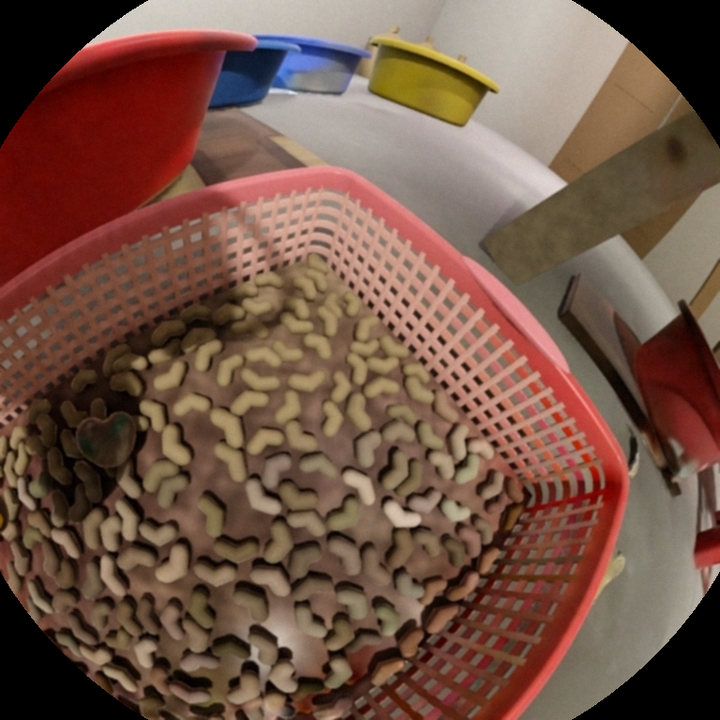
dist the cashew nuts near <266, 506> to the red plastic basket near <217, 201> (millimeters) ... 138
depth to point <98, 421> (millimeters) ... 80
further back: the red plastic basket near <217, 201> or point <585, 202> ... point <585, 202>
the cashew nuts near <266, 506> depth (millimeters) ... 100
range to point <444, 553> (millimeters) ... 115
point <45, 422> z distance from camera (millimeters) ... 77
point <557, 592> depth estimate (millimeters) ... 71
